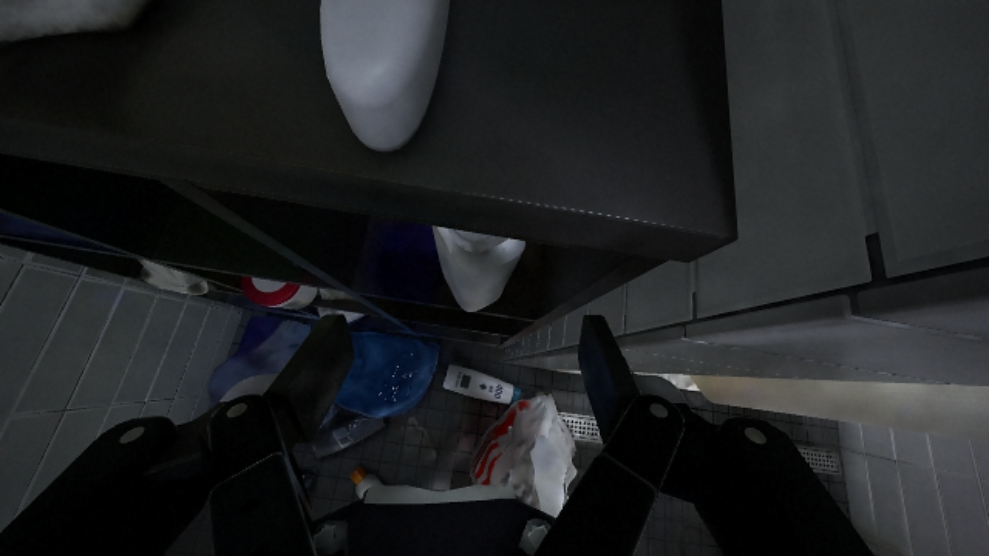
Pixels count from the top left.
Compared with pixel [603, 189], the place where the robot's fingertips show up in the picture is lower.
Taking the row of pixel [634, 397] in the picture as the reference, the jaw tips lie above it.
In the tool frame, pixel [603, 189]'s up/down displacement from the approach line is 5 cm up.
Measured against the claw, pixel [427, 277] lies left.
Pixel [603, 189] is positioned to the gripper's right.
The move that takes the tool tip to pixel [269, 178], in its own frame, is 8 cm to the left, 5 cm up and 3 cm forward.
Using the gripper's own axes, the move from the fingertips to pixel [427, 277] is 7 cm to the left, 13 cm down and 26 cm forward.
